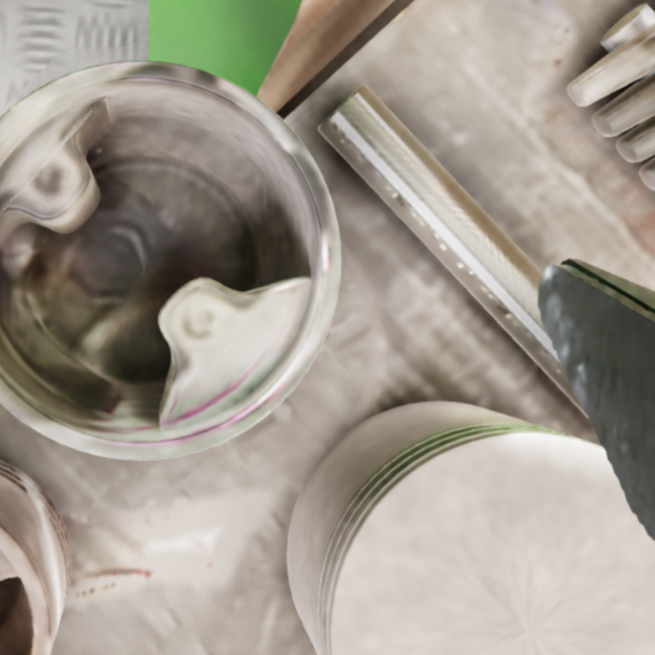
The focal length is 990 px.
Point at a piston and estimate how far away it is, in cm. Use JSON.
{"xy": [136, 210], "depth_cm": 24.4}
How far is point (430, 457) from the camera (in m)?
0.192
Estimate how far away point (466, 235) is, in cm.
23.4
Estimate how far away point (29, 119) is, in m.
0.191
